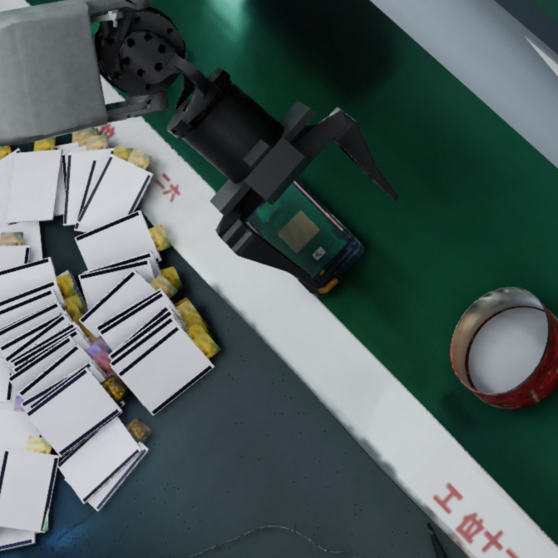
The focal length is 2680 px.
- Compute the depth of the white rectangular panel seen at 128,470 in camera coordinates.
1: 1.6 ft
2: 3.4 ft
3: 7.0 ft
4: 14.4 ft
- 3
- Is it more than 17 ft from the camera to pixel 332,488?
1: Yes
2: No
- 2
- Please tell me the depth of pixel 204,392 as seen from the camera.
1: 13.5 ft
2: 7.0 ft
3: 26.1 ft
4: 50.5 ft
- 2
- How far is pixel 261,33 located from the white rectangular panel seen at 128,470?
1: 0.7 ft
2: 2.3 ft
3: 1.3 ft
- 3
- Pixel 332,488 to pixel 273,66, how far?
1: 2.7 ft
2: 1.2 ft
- 2
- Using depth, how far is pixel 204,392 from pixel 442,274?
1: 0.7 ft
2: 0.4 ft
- 1
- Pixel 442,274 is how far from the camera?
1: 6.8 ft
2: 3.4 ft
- 1
